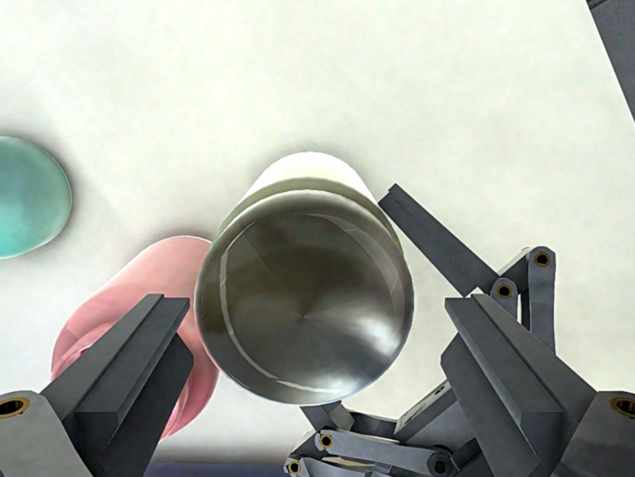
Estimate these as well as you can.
1. Which sits further from the lens, pixel column 634, row 46 or pixel column 283, row 183?
The farther one is pixel column 634, row 46.
2. Which one is less deep in the scene, pixel column 528, row 343 or pixel column 600, row 393?
Pixel column 600, row 393, I think.
3. Pixel column 310, row 400 is how far from the camera, in millimeters?
About 162 mm from the camera.
4. Distance, pixel column 247, row 390 to pixel column 634, row 46, in millimeters?
It's about 710 mm.
5. What's the depth to pixel column 247, row 390, in millimeters?
Maybe 164 mm.
6. How far back from the lens is pixel column 234, row 324, in millimeters?
That's 155 mm.
